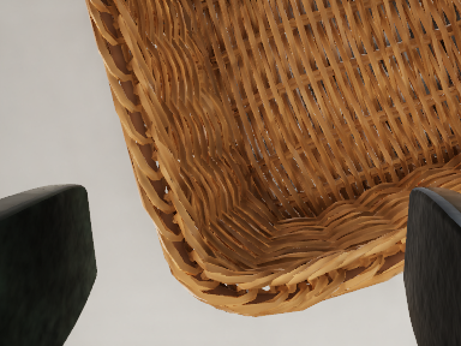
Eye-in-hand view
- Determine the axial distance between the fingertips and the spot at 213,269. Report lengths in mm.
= 64
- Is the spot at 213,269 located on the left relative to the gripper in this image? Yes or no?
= yes
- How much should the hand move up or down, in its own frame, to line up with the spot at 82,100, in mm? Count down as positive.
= 10
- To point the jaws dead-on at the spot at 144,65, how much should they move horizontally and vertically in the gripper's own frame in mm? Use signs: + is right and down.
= [-45, -15]
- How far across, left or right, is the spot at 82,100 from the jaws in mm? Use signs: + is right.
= -92
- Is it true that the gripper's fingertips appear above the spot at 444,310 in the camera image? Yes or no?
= yes
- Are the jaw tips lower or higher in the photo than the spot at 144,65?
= lower
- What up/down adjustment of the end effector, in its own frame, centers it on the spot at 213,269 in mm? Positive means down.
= 47
